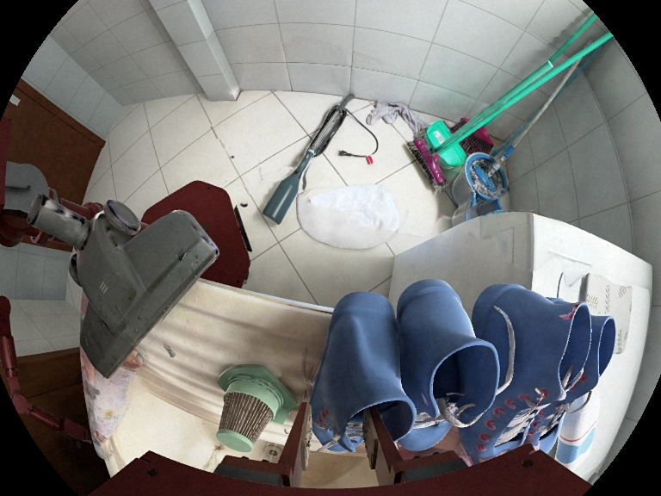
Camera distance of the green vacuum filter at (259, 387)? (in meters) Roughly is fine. 0.23 meters
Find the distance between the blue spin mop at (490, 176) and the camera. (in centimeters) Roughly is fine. 97 centimeters
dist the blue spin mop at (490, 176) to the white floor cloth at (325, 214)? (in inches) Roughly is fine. 33 inches
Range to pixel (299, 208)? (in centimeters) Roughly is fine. 112 centimeters
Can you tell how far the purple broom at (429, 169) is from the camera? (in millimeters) 1089 millimeters
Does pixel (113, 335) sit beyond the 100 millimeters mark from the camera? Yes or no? yes
